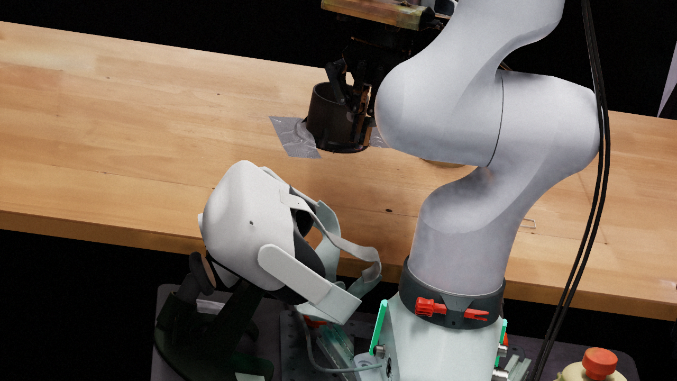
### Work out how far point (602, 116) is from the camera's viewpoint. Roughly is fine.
approximately 2.7 m

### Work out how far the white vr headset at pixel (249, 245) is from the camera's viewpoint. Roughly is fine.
approximately 2.7 m

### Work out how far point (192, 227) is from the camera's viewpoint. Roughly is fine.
approximately 3.1 m

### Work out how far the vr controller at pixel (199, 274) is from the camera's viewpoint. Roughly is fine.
approximately 2.9 m

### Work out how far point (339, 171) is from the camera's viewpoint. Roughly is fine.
approximately 3.3 m

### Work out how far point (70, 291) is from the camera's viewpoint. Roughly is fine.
approximately 4.1 m

